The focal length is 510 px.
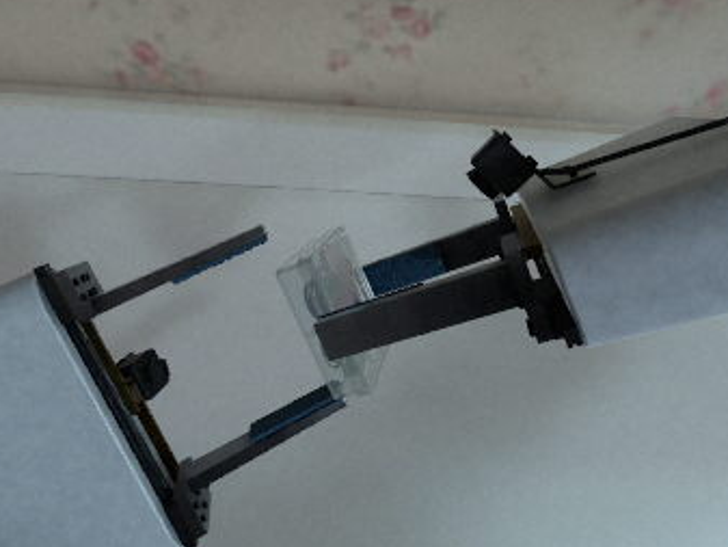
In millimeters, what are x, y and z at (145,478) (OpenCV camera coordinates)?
(-108, 100, 258)

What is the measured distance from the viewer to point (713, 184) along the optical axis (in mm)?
160

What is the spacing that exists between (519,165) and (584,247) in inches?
2.70

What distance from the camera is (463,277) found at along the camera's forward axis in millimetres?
214

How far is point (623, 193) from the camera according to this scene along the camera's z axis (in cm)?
18.3

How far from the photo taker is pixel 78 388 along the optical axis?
23.8 cm

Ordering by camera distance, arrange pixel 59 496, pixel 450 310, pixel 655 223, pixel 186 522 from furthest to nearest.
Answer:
pixel 186 522, pixel 59 496, pixel 450 310, pixel 655 223

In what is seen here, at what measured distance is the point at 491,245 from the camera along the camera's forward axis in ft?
0.941

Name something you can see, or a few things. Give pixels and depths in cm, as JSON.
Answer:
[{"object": "small clear plastic box", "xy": [301, 303], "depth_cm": 24.6}]

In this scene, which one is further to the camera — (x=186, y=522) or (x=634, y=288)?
(x=186, y=522)

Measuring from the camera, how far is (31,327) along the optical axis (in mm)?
230

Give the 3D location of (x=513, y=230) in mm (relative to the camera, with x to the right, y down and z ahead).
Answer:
(81, -25, 282)

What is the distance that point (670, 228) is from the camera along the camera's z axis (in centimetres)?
16.0

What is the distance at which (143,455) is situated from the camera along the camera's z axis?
0.258 meters

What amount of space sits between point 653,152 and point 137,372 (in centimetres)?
28.3

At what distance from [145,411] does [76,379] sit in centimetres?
5.4

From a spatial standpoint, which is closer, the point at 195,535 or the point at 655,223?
the point at 655,223

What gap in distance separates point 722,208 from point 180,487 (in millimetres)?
260
